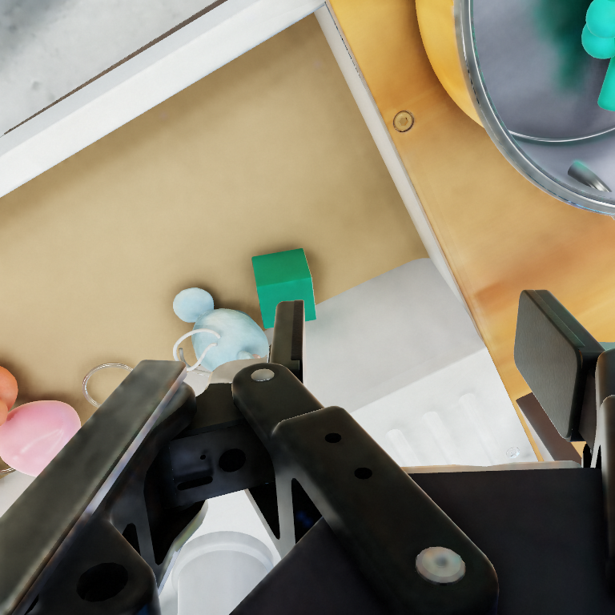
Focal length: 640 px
- Relative to where the hand is now, is the thin ring at [84, 385] left or right?
- Confirmed: left.
- In the wrist camera image, does the gripper need to move up or down to point straight at the surface at [426, 181]?
- Up.
- How far does the light blue toy at [231, 335] sit to either side of the jaws?
- 0.063 m left, roughly.
- Does the surface at [314, 158] lie left or right of the jaws?
- It's left for the surface at [314, 158].
